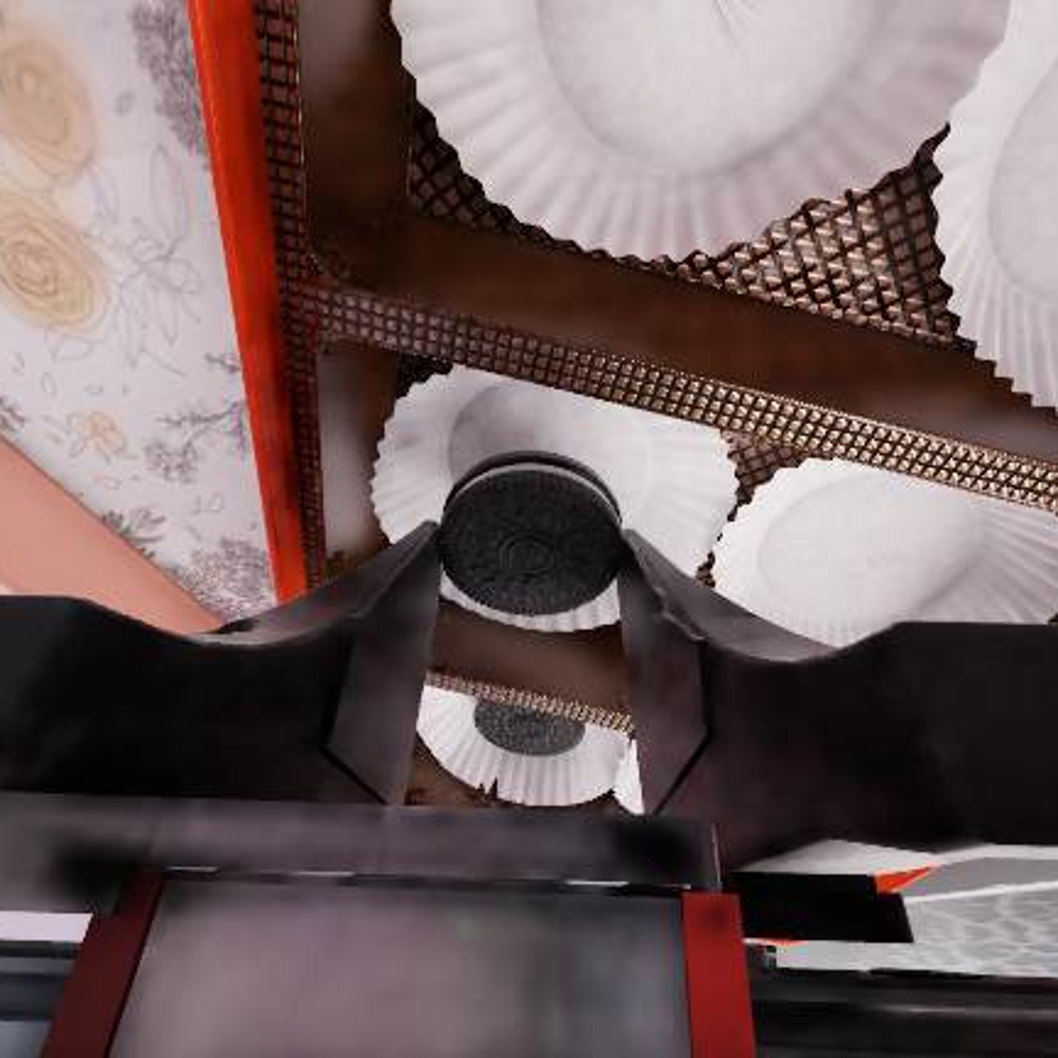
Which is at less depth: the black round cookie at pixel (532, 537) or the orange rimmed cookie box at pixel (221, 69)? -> orange rimmed cookie box
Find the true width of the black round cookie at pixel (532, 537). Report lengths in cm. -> 4.4
